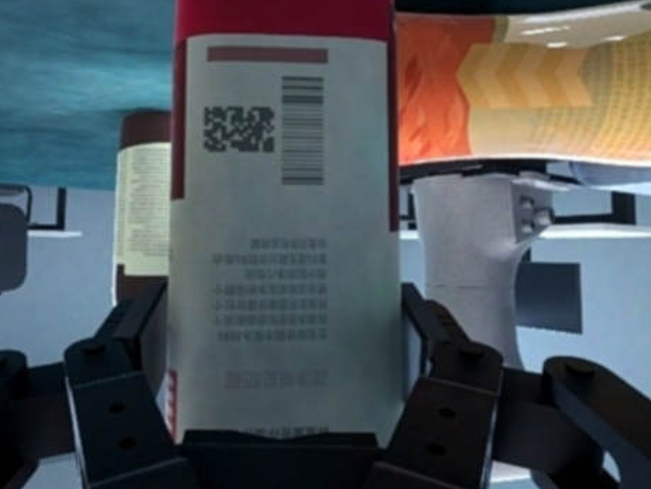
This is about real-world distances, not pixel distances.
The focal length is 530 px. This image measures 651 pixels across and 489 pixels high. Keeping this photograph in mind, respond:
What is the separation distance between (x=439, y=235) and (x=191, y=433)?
0.65 meters

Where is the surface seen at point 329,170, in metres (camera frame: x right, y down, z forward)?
(0.000, -0.018, 0.128)

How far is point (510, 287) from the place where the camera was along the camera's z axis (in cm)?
72.4

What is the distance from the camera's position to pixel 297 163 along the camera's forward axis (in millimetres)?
126

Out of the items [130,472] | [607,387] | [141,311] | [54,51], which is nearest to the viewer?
[130,472]

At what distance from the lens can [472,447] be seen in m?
0.08

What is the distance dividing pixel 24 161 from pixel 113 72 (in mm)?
377

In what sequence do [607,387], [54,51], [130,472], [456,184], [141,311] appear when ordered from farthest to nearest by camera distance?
[456,184] → [54,51] → [141,311] → [607,387] → [130,472]

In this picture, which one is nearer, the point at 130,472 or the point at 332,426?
the point at 130,472

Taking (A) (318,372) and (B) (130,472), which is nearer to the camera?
(B) (130,472)

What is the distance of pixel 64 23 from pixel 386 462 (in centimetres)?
23.5

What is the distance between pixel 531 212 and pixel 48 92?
60.7 cm

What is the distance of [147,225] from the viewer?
36.3cm

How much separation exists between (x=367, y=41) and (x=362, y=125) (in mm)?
21

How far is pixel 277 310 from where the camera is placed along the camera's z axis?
125 mm

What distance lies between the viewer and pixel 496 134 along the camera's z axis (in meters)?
0.21

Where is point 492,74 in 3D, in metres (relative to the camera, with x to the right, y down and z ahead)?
(0.060, -0.063, 0.203)

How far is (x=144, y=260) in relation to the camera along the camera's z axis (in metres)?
0.36

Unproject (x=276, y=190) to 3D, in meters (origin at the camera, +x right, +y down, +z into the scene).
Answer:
(-0.012, -0.013, 0.125)

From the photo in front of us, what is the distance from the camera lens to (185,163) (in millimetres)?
124

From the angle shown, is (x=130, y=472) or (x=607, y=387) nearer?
(x=130, y=472)

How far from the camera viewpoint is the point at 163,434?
0.247 feet

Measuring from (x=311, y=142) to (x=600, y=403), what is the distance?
0.08 m
